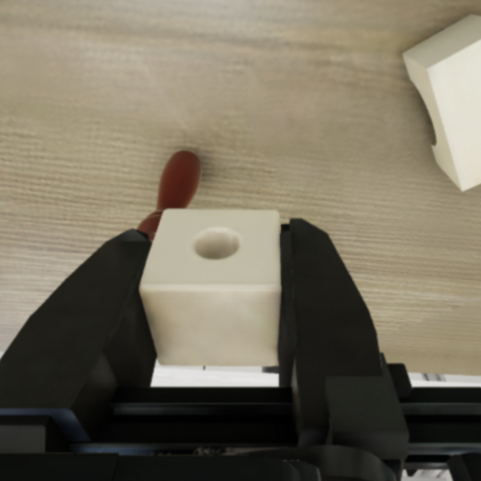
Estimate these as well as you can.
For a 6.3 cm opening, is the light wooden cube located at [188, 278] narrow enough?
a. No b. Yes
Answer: b
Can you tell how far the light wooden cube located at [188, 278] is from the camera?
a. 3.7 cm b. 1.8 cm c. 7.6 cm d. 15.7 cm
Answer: c
